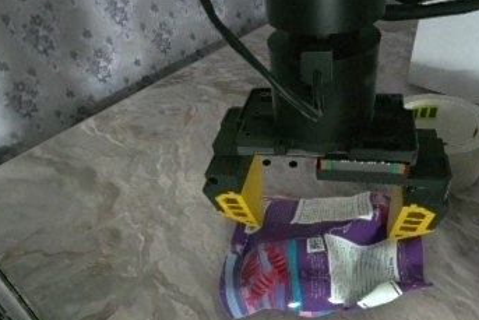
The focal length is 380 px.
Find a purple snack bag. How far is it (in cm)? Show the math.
Position in the image: (298, 278)
Endpoints: (224, 259), (422, 249)
Span in the image = √((422 − 224)² + (259 − 249)²) = 198 px
Actual span ≈ 14.5 cm
Depth = focal length × actual span ÷ span in the image = 380 × 14.5 ÷ 198 = 27.8 cm
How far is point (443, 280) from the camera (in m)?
0.288
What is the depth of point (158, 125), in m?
0.485
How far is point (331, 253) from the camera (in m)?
0.266
